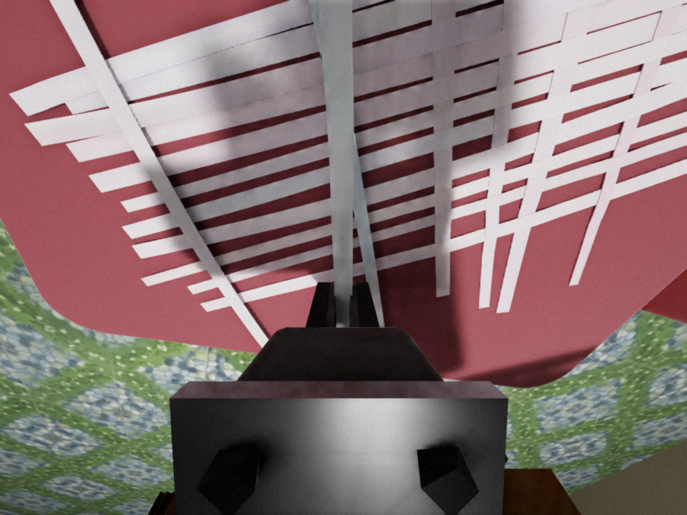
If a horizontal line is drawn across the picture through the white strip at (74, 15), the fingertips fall below it.
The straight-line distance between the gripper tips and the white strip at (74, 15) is 16 cm.
